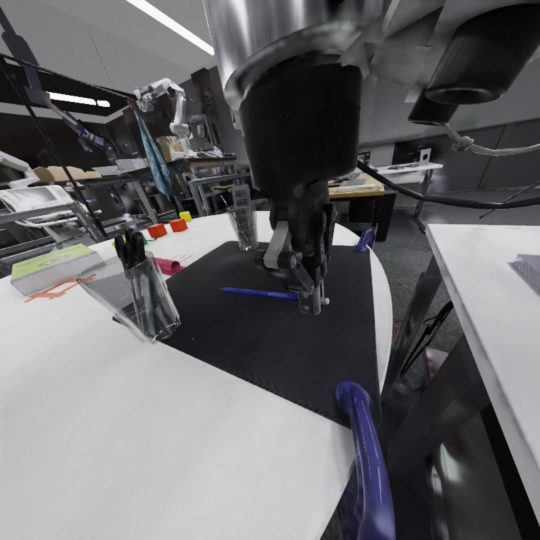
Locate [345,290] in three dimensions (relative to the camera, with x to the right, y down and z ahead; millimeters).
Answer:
(129, 35, 288)

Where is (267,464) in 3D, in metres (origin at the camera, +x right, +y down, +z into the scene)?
(-0.002, 0.152, 0.133)

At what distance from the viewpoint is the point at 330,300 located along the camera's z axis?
0.273m

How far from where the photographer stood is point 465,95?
0.198 feet

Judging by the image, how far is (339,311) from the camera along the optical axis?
0.251 metres

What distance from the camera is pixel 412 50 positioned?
0.066 meters

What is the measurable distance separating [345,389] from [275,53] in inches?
9.23

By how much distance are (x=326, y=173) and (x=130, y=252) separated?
9.25 inches

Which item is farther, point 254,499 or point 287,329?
point 287,329

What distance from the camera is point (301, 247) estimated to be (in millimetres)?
123

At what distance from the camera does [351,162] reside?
9.9 cm

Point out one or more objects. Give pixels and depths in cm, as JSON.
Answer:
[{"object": "dark blue pencil", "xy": [249, 292], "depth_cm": 22.9}, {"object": "purple-blue curved tube", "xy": [368, 512], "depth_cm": 9.9}]

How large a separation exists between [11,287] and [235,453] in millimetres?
840

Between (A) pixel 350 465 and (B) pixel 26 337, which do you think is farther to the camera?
(B) pixel 26 337

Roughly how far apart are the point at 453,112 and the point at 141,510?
32.8 cm

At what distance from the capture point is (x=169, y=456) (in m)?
0.144

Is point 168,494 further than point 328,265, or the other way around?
point 328,265

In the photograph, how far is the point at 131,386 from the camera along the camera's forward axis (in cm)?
20.1
